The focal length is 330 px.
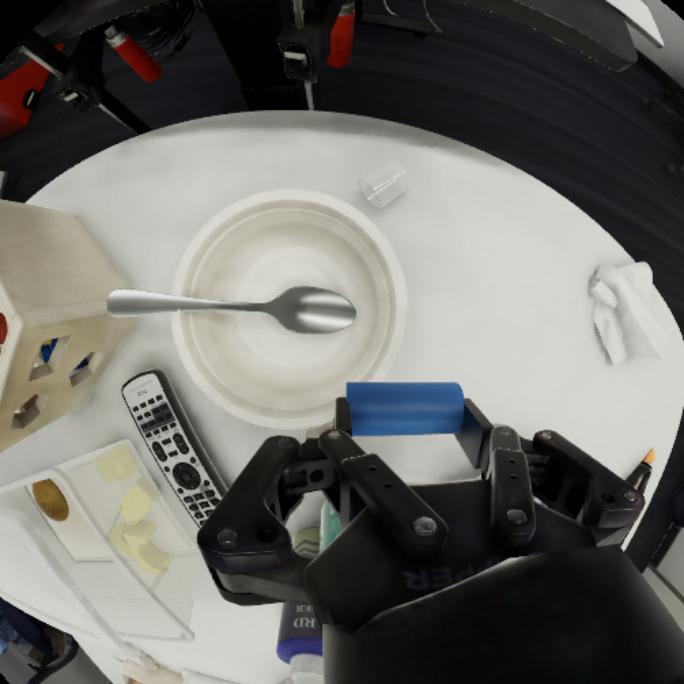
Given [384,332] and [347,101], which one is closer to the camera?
[384,332]

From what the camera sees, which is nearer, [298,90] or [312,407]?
[312,407]

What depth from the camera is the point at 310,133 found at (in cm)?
23.5

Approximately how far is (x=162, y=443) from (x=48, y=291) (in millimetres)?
163

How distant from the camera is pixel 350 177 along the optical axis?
241mm

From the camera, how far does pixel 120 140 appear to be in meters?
0.90

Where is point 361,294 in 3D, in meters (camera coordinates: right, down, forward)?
(0.014, -0.036, 0.242)

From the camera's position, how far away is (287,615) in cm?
18.0

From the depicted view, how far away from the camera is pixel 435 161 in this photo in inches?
9.38

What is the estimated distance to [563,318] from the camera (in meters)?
0.26

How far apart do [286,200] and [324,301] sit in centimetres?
8.3

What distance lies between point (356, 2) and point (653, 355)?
4.224 ft

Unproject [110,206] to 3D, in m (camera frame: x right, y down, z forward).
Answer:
(-0.222, -0.134, 0.242)

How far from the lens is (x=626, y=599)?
0.075ft

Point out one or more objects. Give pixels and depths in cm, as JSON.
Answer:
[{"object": "silver spoon", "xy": [318, 313], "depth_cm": 24.7}, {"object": "remote control", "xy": [186, 475], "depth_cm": 25.4}, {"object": "white bin lid", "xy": [80, 604], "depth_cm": 17.4}, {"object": "crumpled white napkin", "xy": [619, 325], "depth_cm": 25.3}, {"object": "wooden shape sorter toy box", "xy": [15, 268], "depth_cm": 13.0}, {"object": "blue cylinder", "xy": [427, 405], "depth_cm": 15.3}]

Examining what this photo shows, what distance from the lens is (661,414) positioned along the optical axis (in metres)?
0.27

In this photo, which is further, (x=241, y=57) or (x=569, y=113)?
(x=569, y=113)

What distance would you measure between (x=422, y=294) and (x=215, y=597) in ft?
1.44
